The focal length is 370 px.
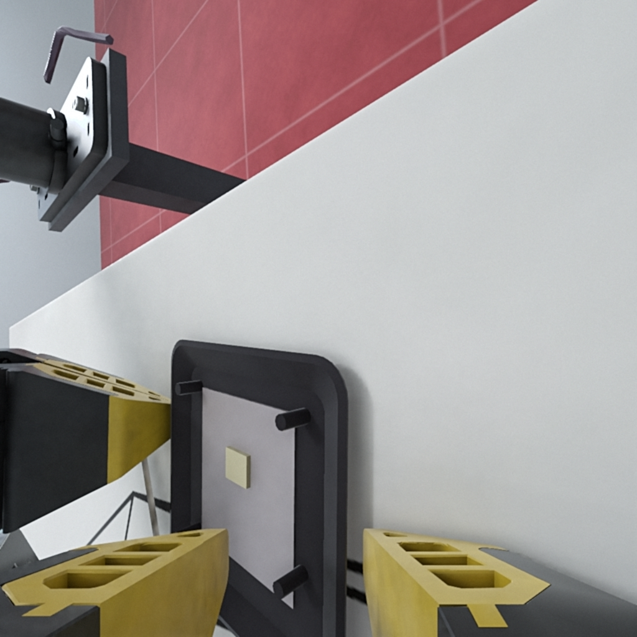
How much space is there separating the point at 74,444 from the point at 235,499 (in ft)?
0.217

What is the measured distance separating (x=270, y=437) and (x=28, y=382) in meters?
0.092

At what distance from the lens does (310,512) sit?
11.7 centimetres

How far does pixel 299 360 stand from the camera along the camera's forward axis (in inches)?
4.47

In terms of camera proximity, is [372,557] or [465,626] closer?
[465,626]

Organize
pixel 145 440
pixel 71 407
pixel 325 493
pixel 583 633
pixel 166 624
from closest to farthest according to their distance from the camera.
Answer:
pixel 583 633 → pixel 166 624 → pixel 325 493 → pixel 71 407 → pixel 145 440

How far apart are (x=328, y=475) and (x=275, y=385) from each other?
0.035 metres

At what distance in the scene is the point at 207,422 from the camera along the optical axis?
0.524 ft

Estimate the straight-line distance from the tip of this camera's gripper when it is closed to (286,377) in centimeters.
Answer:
5.0

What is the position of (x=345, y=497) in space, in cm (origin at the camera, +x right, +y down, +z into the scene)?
(0.7, 4.9, 10.2)

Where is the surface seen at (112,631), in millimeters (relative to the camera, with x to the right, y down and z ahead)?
(-28, 42, 50)

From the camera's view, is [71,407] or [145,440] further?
[145,440]

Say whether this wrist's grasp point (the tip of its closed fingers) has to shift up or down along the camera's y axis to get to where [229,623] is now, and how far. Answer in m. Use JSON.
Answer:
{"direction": "down", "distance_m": 0.051}

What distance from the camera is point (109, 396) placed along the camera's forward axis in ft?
0.490

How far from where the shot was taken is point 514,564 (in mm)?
66

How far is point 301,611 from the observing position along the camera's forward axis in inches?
4.74

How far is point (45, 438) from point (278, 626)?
10.9 cm

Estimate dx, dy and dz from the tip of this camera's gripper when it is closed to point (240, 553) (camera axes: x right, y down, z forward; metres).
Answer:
(-0.024, 0.025, 0.039)

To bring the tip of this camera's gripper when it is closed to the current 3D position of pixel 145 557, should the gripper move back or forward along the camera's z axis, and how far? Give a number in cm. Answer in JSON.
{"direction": "back", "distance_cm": 3.2}

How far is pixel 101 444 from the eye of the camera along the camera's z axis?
0.486ft

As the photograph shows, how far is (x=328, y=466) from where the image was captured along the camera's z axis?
0.110m

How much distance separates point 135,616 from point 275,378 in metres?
0.077

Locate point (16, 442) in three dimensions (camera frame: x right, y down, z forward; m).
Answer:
(-0.110, 0.045, 0.136)

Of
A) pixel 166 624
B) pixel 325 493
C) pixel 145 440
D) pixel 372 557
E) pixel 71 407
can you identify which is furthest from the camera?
pixel 145 440

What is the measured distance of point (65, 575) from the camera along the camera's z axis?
0.202ft

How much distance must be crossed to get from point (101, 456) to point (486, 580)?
0.144 metres

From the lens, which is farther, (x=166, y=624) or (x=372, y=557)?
(x=372, y=557)
